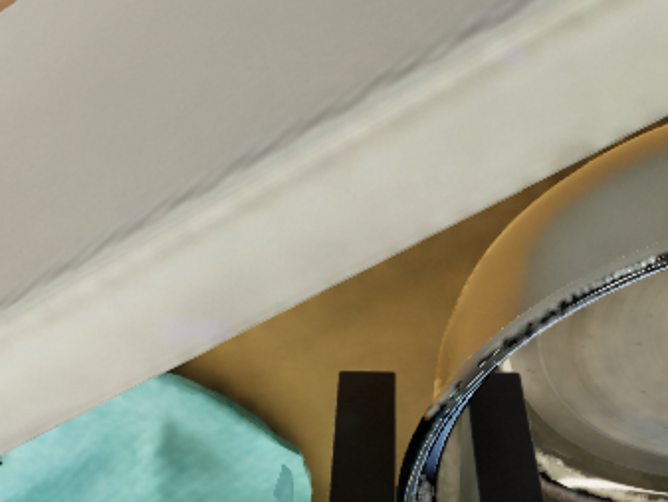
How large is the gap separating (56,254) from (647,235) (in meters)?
0.059

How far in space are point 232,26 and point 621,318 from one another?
65 millimetres

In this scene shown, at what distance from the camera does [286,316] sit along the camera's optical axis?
20.9 centimetres

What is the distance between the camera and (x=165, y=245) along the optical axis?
0.116m

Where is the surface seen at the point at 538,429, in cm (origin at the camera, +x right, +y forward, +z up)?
(2.9, 19.1, -2.6)

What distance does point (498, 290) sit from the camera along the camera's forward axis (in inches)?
5.83

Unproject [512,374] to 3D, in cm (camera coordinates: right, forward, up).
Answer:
(2.2, 16.1, -1.5)

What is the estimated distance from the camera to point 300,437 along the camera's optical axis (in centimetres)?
22.6

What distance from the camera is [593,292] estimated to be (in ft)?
0.420

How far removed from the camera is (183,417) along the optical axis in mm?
215

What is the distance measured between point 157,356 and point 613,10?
2.10 inches

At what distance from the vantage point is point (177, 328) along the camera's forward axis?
122mm

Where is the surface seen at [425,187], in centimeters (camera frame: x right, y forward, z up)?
(0.8, 10.9, 0.5)

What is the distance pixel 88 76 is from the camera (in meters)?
0.179

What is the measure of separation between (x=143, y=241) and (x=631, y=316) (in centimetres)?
8.0

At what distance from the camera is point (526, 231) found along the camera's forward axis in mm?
149
